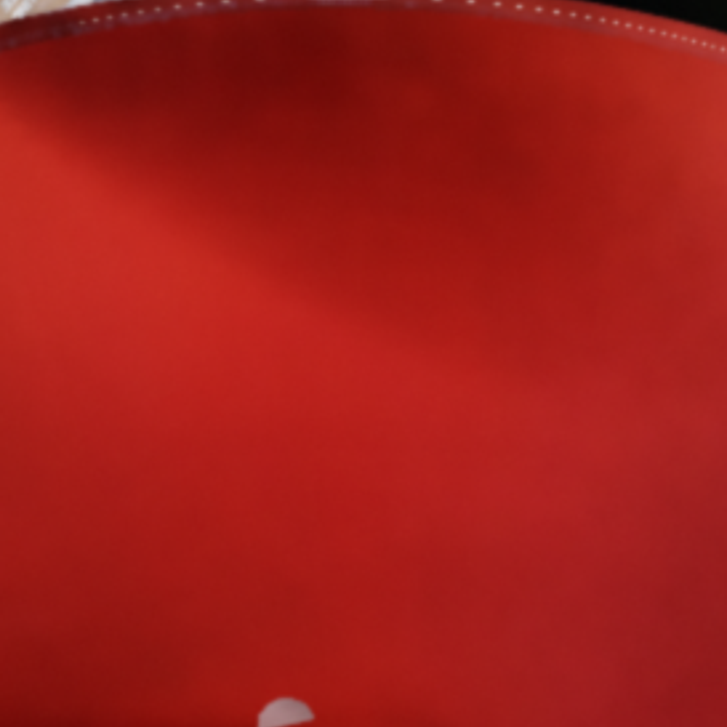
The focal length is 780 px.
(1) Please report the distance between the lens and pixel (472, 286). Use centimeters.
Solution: around 6.2 centimeters
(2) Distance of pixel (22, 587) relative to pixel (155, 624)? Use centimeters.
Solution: around 2.0 centimeters
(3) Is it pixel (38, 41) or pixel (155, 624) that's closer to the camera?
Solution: pixel (38, 41)
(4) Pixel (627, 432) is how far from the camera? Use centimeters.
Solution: around 6.3 centimeters
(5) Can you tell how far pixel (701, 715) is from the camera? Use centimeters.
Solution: around 6.8 centimeters
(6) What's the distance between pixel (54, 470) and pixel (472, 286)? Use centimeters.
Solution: around 3.9 centimeters
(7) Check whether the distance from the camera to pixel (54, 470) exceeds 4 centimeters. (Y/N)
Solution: Y
